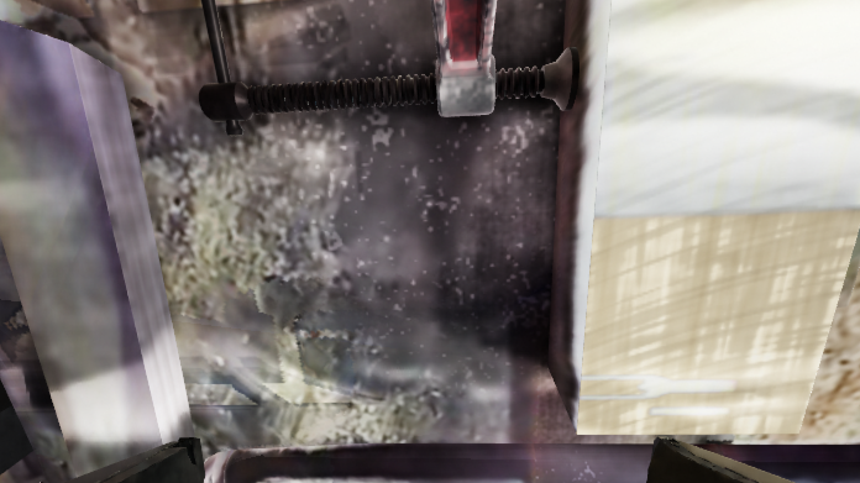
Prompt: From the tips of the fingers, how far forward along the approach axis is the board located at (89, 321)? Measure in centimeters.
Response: Close to 8.4 centimeters.

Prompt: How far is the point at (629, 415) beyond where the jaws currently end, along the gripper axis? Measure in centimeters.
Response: That'd be 5.2 centimeters.

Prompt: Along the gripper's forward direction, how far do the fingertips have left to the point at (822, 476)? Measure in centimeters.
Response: Roughly 9.0 centimeters.

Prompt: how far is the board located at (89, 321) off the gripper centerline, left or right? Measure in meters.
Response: 0.128 meters to the left or so.

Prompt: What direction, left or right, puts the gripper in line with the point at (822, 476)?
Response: Confirmed: right.

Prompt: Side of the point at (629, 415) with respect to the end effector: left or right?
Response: Should be right.

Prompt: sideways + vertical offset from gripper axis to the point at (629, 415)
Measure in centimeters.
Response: Move the gripper 6.7 centimeters to the right and 2.6 centimeters down.

